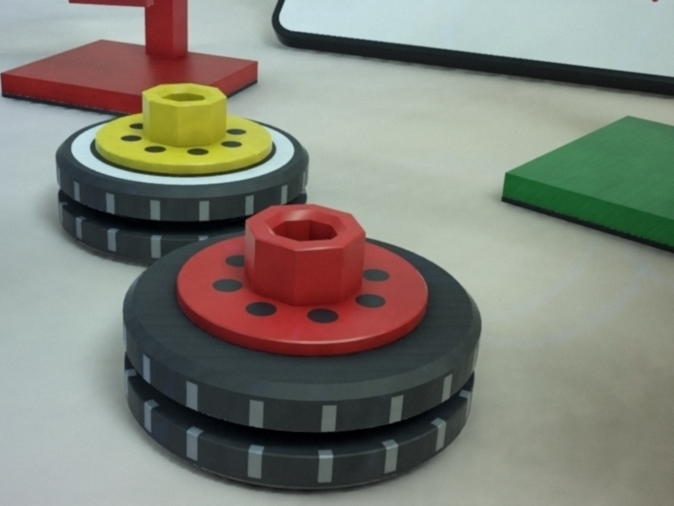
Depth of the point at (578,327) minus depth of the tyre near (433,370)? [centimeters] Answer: About 6.5 centimeters
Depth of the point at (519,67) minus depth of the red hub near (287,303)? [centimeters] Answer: About 27.7 centimeters
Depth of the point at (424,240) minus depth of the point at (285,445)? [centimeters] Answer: About 11.1 centimeters
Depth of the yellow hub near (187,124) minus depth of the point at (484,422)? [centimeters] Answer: About 6.5 centimeters
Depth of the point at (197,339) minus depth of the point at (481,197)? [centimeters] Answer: About -14.1 centimeters
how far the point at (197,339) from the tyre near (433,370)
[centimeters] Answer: About 4.3 centimeters
